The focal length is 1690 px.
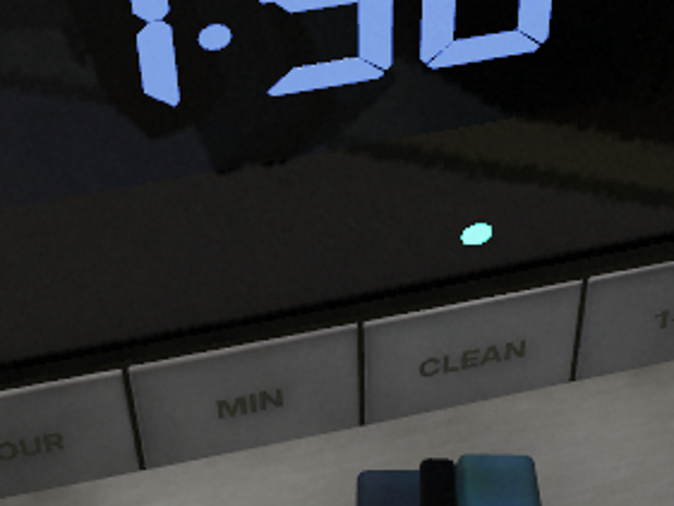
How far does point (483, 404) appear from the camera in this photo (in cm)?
12.9

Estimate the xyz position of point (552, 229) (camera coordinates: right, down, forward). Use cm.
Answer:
(1.5, -0.2, 11.5)

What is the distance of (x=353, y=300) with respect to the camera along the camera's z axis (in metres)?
0.116

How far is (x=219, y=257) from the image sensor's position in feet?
0.358

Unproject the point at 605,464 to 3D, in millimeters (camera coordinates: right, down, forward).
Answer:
(22, 17, 140)

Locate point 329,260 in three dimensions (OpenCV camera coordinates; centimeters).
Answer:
(0.0, 0.0, 11.2)

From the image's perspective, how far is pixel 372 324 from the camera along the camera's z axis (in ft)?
0.382

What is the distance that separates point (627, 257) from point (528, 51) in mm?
23

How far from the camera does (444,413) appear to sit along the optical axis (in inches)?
5.06

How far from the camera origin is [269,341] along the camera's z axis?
0.379 ft

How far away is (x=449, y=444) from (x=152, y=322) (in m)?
0.030

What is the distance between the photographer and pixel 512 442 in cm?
13.4

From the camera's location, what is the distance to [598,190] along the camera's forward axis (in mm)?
113

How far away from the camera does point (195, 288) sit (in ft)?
0.364

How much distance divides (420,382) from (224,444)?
1.5cm
